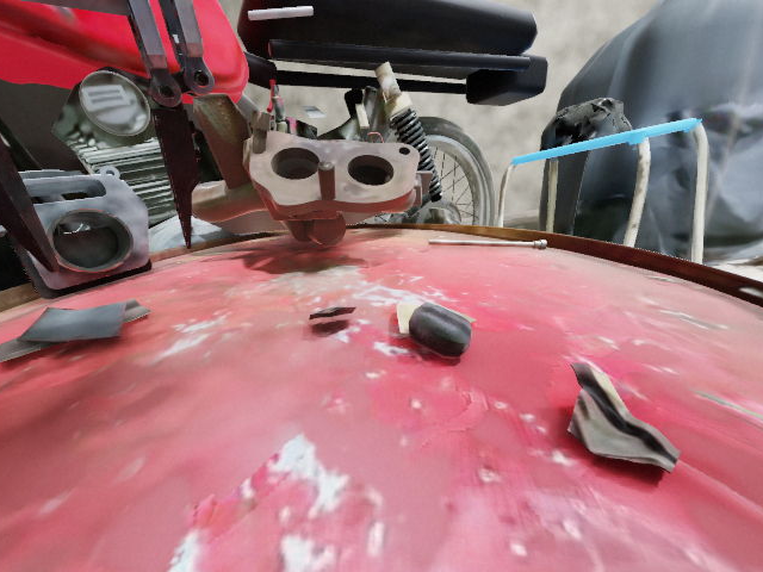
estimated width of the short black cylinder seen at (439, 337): 0.026 m
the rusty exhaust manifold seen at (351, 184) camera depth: 0.226 m
